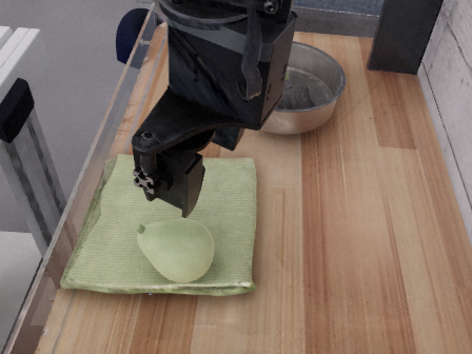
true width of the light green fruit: 3.6 cm
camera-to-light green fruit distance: 24.9 cm
